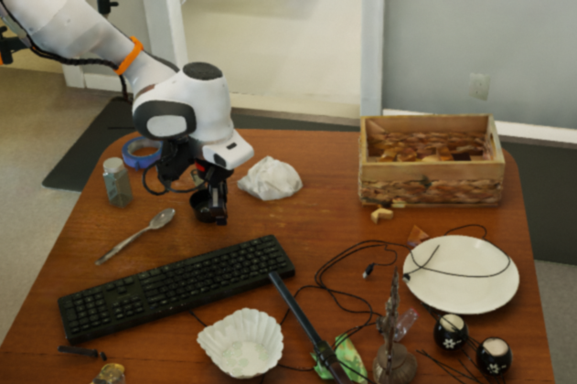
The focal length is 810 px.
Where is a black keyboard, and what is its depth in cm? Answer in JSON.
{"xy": [119, 312], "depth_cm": 152.5}
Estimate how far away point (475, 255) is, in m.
1.641
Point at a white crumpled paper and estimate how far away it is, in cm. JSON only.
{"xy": [281, 179], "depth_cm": 183.1}
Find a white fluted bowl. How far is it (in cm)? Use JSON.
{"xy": [225, 332], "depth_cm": 147.9}
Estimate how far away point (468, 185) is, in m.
1.748
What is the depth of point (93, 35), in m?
1.353
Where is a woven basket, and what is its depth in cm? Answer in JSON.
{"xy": [437, 178], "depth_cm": 173.8}
